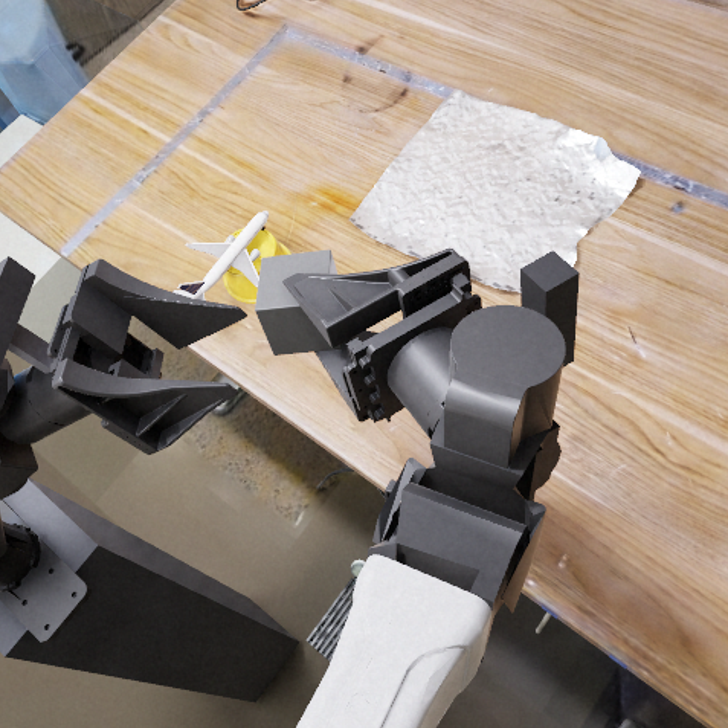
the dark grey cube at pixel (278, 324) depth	539 millimetres.
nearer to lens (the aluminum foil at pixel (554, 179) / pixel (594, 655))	The aluminum foil at pixel (554, 179).
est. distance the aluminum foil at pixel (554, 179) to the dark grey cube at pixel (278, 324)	500 millimetres.
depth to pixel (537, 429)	409 millimetres.
